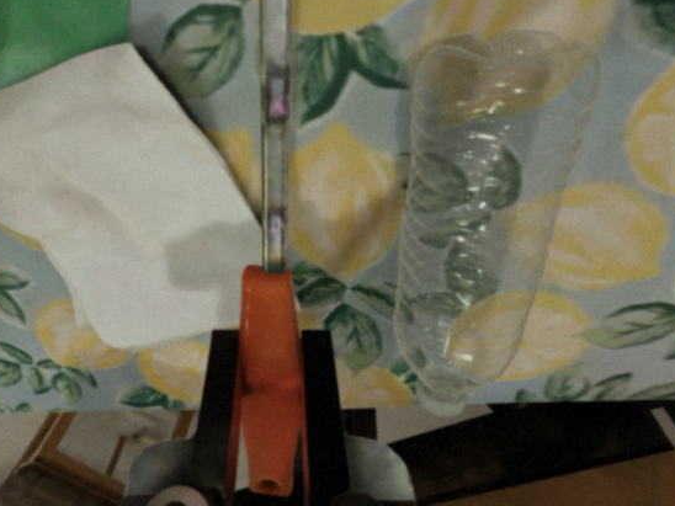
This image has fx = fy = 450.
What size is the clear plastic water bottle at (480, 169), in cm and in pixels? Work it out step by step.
Actual span ≈ 15.8 cm
Opposite edges: (417, 376), (524, 29)
Span in the image = √((524 − 417)² + (376 − 29)²) = 363 px
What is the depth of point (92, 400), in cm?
37.8
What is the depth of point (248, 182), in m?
0.241
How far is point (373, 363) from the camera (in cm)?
30.2
